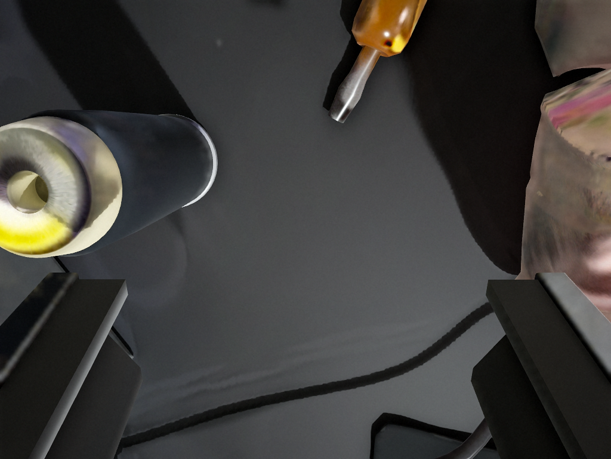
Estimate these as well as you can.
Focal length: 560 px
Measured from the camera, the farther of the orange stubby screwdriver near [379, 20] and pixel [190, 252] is pixel [190, 252].
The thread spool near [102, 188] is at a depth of 4.9 inches.
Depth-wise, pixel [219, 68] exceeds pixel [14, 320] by 6.1 inches.
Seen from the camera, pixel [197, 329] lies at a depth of 9.8 inches.
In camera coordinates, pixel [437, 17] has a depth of 8.7 inches.
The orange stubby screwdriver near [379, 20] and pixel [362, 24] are 0.3 inches apart.
